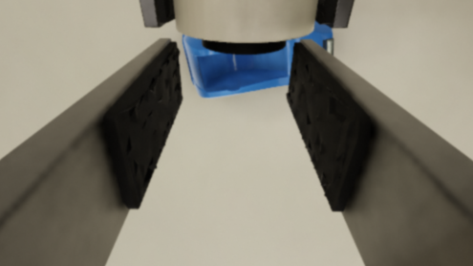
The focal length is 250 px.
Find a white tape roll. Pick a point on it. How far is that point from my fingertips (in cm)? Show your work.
Where the fingertips would meet: pixel (235, 72), depth ≈ 9.1 cm
White tape roll: pixel (263, 16), depth ≈ 5.8 cm
Ahead = object depth - fingertip depth = 5.8 - 9.1 = -3.3 cm
Right of the fingertips ≈ 0.6 cm
Down from the fingertips ≈ -0.7 cm
Distance = √(ahead² + right² + down²) = √((-3.3)² + 0.6² + (-0.7)²) = 3.4 cm
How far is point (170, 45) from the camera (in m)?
0.081
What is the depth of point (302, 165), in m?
0.252
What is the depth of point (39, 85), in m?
0.214
